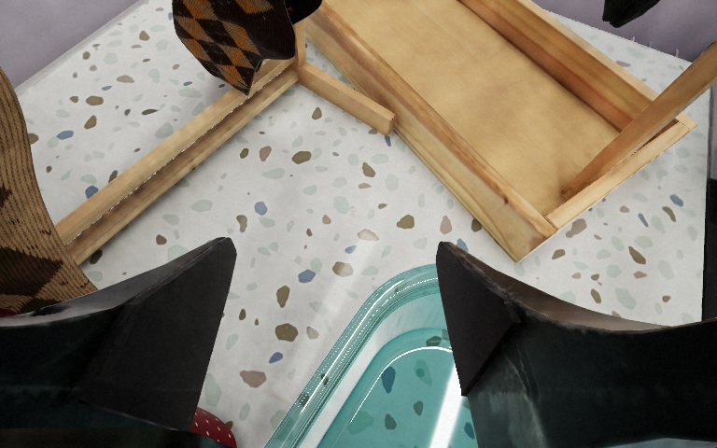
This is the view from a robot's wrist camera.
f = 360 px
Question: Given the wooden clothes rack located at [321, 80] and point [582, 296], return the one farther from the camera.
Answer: The wooden clothes rack located at [321, 80] lies farther out.

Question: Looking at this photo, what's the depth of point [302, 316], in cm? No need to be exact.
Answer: Point [302, 316] sits about 30 cm away.

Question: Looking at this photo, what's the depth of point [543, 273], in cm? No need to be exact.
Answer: 34 cm.

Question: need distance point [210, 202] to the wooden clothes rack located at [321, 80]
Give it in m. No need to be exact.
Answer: They're about 0.18 m apart.

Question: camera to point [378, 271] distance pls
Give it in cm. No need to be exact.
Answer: The depth is 33 cm.

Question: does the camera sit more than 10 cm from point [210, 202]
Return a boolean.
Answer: True

